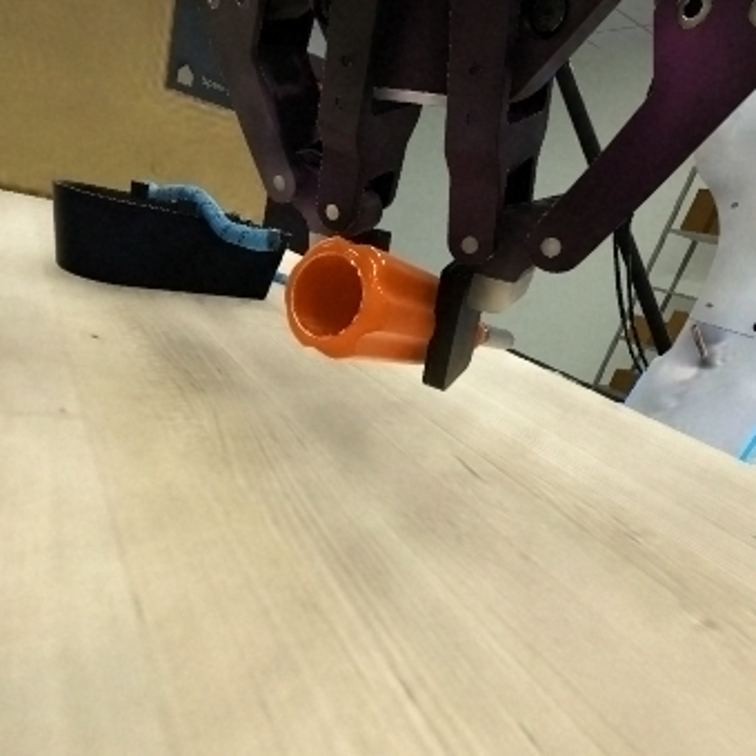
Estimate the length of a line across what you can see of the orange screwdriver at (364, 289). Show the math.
Real size ≈ 2.6 cm
Edge pixels: (345, 359), (376, 249)
Apparent size = √((376 - 345)² + (359 - 249)²) = 114 px
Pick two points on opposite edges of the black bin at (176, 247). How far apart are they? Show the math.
Real size ≈ 17.3 cm
Edge pixels: (53, 224), (284, 253)
Apparent size = √((284 - 53)² + (253 - 224)²) = 233 px
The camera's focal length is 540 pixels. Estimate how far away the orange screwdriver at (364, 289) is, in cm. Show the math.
Distance from the camera = focal length · real size / apparent size = 540 · 2.6 / 114 = 12.3 cm
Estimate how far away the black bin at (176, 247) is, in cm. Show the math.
Distance from the camera = focal length · real size / apparent size = 540 · 17.3 / 233 = 40.1 cm
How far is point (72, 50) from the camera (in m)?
0.71
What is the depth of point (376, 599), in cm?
14.1
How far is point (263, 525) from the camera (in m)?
0.16
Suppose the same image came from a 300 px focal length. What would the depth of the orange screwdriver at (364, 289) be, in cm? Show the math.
Distance from the camera = focal length · real size / apparent size = 300 · 2.6 / 114 = 6.8 cm
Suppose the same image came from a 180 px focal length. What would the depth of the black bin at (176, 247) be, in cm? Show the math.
Distance from the camera = focal length · real size / apparent size = 180 · 17.3 / 233 = 13.4 cm
